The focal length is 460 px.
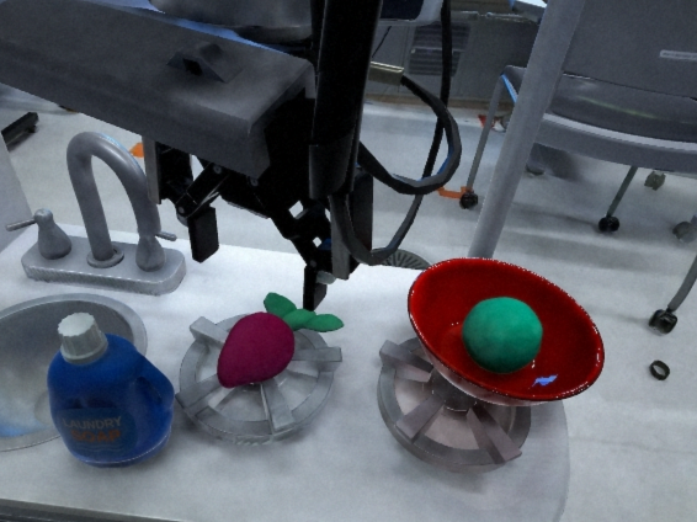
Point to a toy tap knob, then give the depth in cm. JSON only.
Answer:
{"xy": [51, 238], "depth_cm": 45.1}

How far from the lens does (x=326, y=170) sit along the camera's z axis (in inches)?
4.93

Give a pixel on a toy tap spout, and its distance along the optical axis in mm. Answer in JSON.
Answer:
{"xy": [133, 187], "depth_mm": 368}

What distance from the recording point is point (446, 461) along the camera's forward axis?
0.344 meters

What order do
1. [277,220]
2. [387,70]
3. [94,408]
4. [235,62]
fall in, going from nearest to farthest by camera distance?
[235,62] < [387,70] < [277,220] < [94,408]

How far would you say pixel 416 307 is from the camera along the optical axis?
1.294ft

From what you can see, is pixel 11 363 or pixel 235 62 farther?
pixel 11 363

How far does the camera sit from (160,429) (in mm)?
316

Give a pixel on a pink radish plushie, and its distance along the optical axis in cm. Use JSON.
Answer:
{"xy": [250, 358], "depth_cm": 34.3}

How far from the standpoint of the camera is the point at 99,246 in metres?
0.453

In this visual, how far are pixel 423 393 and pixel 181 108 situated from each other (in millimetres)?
321

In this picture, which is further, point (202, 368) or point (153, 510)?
point (202, 368)

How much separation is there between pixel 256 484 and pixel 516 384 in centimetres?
22.3

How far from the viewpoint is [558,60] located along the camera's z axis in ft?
1.137

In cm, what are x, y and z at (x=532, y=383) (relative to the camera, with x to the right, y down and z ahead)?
(15.7, 10.4, 38.8)

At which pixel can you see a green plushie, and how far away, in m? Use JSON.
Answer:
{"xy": [516, 342], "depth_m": 0.356}

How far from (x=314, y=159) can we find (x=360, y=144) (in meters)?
0.014

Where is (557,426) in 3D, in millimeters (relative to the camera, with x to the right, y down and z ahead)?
(179, 142, 391)

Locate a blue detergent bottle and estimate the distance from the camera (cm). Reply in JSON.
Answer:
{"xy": [124, 431], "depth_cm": 29.8}

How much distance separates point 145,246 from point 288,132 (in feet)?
1.212

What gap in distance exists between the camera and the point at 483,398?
1.118 feet

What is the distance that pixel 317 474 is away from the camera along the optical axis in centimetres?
33.8
